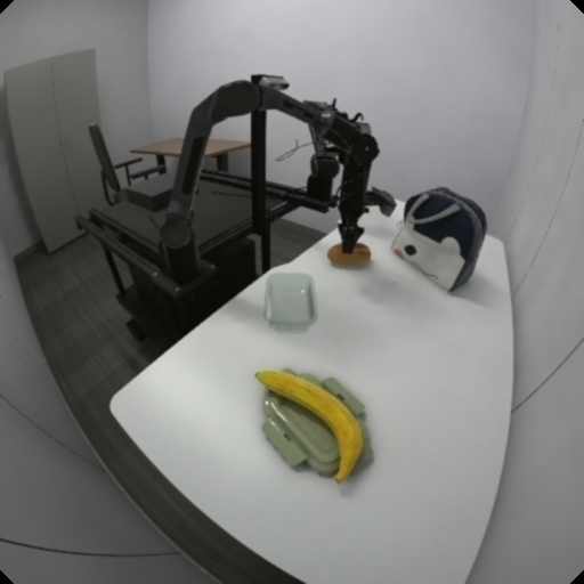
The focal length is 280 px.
**The yellow banana seen at 281,383 or the dark blue lunch bag seen at 451,258: which one is nearer the camera?**
The yellow banana.

**Depth of the lunch box seen at 301,307 from the viewer, in centimetres?**
56.6 cm.

**The spot at 135,334 or the spot at 551,185: which one is nearer the camera?**
The spot at 551,185.

